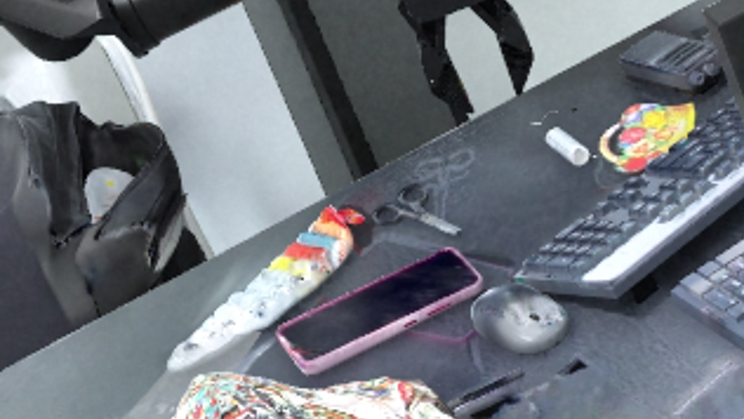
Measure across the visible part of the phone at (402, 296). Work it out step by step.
Actual size: about 18.0 cm
Endpoints: (289, 354), (470, 263)
Apparent size = sqrt((470 - 289)^2 + (354 - 263)^2) = 203 px
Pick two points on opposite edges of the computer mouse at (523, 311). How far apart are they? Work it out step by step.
Actual size: about 5.9 cm
Endpoints: (505, 348), (534, 289)
Apparent size = sqrt((534 - 505)^2 + (348 - 289)^2) = 66 px
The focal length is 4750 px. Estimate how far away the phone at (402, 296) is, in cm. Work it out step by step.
Depth = focal length * actual size / apparent size = 4750 * 18.0 / 203 = 421.2 cm
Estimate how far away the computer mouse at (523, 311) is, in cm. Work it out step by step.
Depth = focal length * actual size / apparent size = 4750 * 5.9 / 66 = 424.6 cm
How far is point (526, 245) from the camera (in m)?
4.25
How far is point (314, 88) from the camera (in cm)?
478.7
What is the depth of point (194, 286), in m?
4.38
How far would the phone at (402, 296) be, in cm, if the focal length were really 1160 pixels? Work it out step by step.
Depth = focal length * actual size / apparent size = 1160 * 18.0 / 203 = 102.9 cm
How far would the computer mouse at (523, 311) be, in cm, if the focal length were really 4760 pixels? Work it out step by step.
Depth = focal length * actual size / apparent size = 4760 * 5.9 / 66 = 425.5 cm
